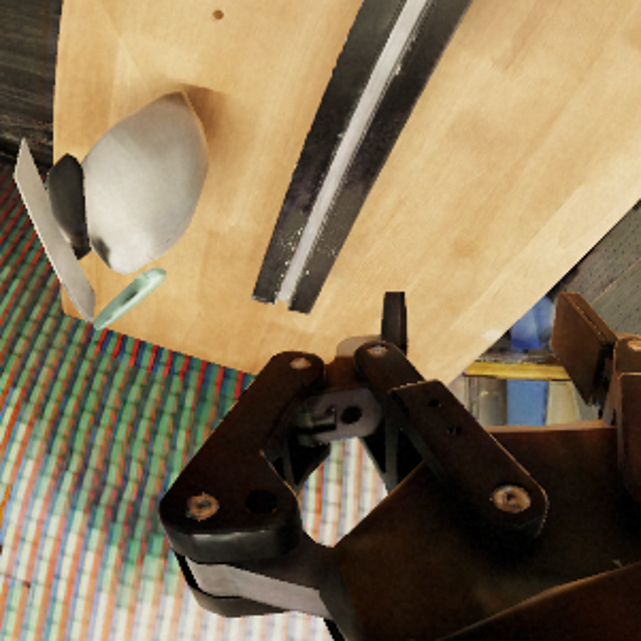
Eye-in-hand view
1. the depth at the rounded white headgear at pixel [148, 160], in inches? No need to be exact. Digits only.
13
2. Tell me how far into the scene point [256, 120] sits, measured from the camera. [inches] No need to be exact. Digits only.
17
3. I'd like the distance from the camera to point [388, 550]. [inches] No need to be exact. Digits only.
3
